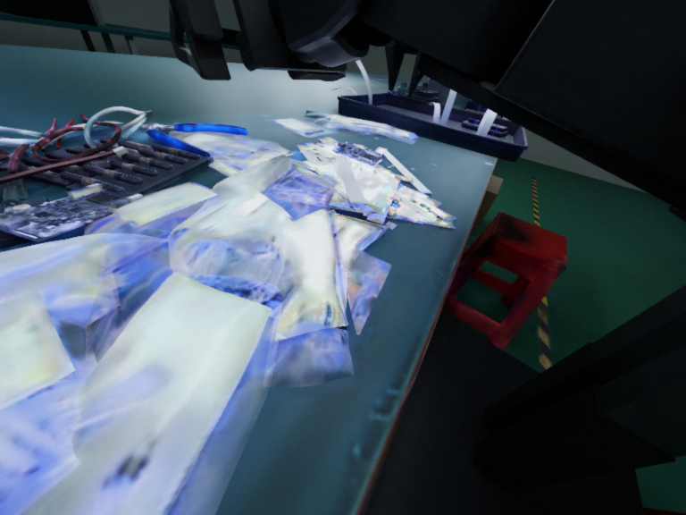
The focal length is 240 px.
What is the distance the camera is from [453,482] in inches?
20.56

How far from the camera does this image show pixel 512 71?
10.2cm

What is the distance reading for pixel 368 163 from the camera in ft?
1.008

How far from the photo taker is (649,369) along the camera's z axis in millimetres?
300

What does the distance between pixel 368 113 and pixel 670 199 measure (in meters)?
0.505

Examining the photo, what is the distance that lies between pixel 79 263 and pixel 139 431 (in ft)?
0.316

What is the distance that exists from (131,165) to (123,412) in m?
0.206

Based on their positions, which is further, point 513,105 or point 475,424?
point 475,424

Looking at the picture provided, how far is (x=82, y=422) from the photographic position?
0.072 m

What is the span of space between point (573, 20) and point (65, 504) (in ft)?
0.707

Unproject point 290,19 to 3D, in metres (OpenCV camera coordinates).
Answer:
(-0.031, -0.142, 0.142)

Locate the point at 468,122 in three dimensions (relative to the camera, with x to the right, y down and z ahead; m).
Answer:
(0.327, -0.351, 0.619)

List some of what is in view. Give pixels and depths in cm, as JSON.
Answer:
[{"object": "red stool", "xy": [528, 240], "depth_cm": 91.4}, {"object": "red wires", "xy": [121, 151], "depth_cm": 20.9}]

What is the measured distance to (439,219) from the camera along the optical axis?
0.737ft

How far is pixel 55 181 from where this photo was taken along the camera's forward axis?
0.582 feet

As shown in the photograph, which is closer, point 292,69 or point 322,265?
point 322,265

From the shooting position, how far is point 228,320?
103 mm

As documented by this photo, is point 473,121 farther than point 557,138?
Yes
